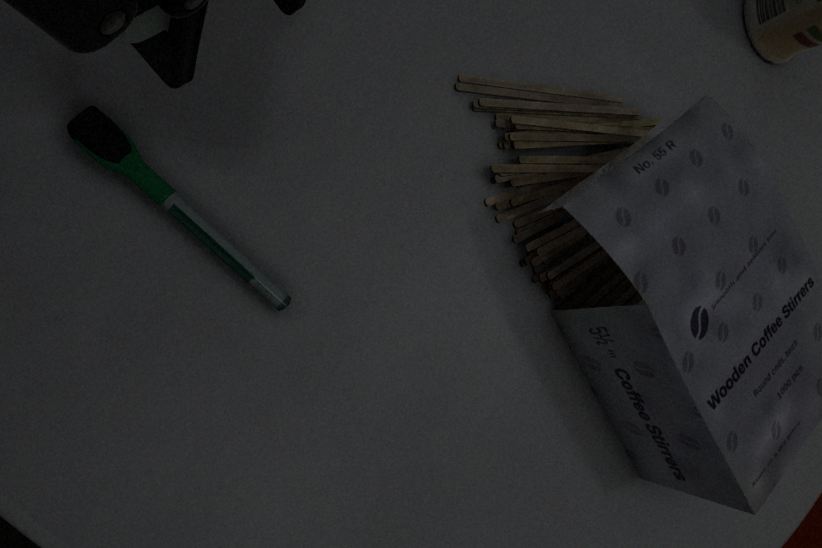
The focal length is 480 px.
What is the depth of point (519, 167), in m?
0.295
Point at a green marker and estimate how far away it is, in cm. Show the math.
Position in the image: (190, 218)
Edge pixels: (167, 198), (286, 306)
Size in pixels = sqrt((286 - 167)**2 + (306 - 198)**2) = 161 px
Real size ~ 7.4 cm
Distance = focal length * real size / size in pixels = 480 * 7.4 / 161 = 22.1 cm
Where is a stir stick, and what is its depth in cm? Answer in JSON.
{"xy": [600, 159], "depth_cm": 32.1}
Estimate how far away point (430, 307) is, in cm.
27.7
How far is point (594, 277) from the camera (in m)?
0.325
